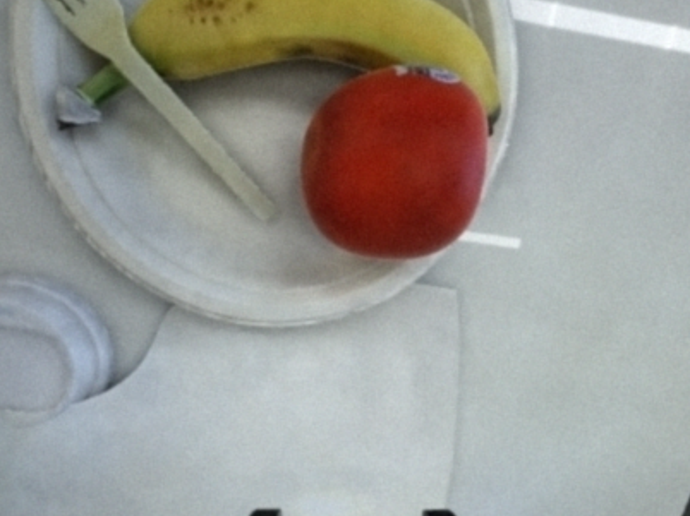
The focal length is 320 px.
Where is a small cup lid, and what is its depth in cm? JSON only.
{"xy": [66, 347], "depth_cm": 17.0}
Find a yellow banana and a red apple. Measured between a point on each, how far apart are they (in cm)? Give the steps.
Yellow banana: pixel (378, 35), depth ≈ 13.1 cm
Red apple: pixel (399, 175), depth ≈ 10.6 cm
Gap across the image ≈ 6.5 cm
Depth gap = 13.1 − 10.6 = 2.5 cm
Distance = √(gap across the image² + depth gap²) = √(6.5² + 2.5²) = 7.0 cm
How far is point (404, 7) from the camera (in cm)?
12.9
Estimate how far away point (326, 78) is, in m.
0.164
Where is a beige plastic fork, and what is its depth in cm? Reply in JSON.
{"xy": [100, 24], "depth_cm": 13.9}
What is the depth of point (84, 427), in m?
0.188
